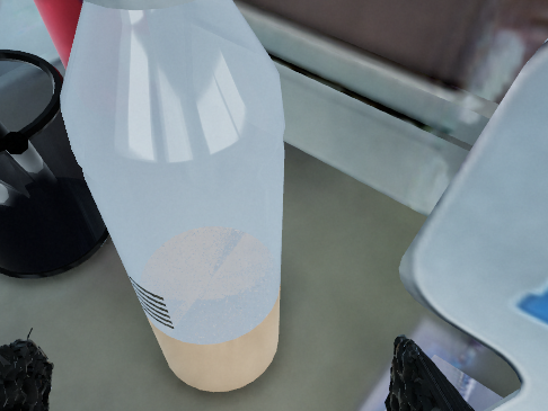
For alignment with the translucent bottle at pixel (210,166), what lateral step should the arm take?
3 millimetres left.
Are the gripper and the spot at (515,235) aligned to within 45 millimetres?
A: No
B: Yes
A
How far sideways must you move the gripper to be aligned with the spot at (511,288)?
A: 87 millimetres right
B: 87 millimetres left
A
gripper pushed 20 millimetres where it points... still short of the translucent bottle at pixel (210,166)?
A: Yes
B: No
A
